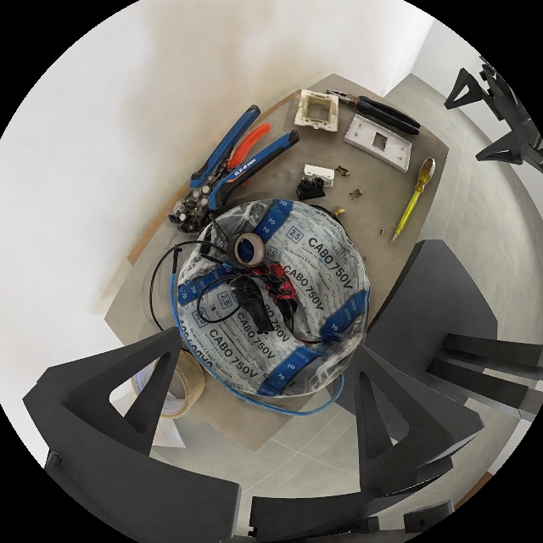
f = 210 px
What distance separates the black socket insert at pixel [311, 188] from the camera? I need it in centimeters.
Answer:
roughly 25.8 centimeters
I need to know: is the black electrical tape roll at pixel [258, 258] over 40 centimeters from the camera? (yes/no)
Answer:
no
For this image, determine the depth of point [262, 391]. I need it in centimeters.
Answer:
roughly 21.5 centimeters
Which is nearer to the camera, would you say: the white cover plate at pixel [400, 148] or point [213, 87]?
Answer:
point [213, 87]
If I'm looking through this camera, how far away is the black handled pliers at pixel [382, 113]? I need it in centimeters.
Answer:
roughly 28.0 centimeters
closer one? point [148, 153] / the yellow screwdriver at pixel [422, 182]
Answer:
point [148, 153]
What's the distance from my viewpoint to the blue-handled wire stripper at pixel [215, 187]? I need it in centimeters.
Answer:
roughly 25.7 centimeters
